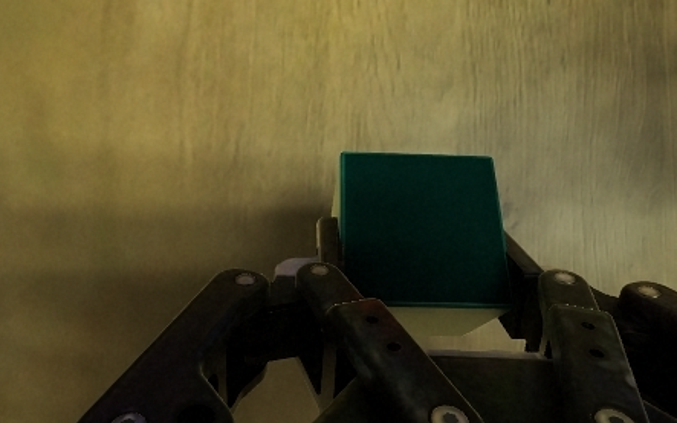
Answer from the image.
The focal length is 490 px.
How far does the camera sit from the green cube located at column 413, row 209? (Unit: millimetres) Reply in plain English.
About 152 mm.
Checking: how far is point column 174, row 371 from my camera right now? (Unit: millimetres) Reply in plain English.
Estimated at 86 mm.
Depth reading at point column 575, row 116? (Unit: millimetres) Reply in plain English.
Roughly 254 mm.
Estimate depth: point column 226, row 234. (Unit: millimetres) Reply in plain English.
Somewhere near 244 mm.
